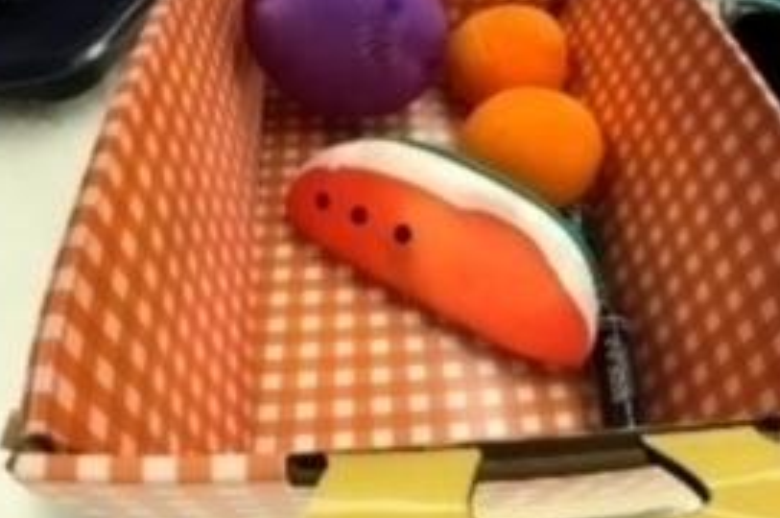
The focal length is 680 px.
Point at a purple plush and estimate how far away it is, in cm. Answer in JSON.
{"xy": [358, 33], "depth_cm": 22.6}
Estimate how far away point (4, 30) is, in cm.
31.7
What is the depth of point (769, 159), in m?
0.176
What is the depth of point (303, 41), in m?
0.224
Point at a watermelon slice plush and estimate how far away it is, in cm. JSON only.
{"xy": [407, 200], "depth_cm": 22.0}
